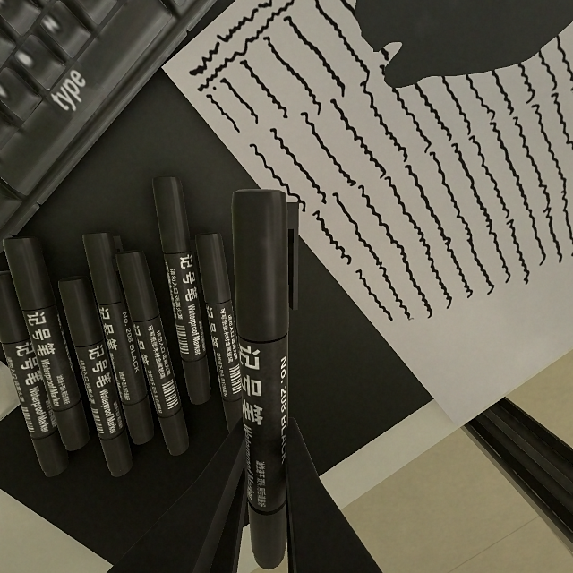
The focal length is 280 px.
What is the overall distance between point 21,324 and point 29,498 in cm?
14.5

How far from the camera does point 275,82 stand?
14.6cm

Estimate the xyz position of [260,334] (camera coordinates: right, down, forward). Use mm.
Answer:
(-7, 13, 75)

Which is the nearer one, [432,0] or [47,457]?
[432,0]

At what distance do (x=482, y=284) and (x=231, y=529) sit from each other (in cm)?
19.1

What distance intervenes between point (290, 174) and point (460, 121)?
0.330 ft

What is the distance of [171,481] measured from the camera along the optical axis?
207mm

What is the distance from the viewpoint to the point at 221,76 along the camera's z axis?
0.141 m

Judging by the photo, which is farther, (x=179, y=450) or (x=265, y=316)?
(x=179, y=450)

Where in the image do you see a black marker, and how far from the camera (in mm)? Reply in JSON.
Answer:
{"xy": [257, 407], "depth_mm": 83}

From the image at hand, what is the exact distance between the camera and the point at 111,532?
0.216 m

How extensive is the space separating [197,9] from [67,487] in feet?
1.019

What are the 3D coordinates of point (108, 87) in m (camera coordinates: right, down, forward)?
(-0.085, -0.095, 0.132)

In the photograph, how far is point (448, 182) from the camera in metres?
0.164

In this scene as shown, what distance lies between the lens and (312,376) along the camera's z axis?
192 mm

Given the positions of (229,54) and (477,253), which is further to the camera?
(477,253)

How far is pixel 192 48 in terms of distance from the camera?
0.136 m

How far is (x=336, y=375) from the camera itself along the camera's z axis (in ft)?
0.633
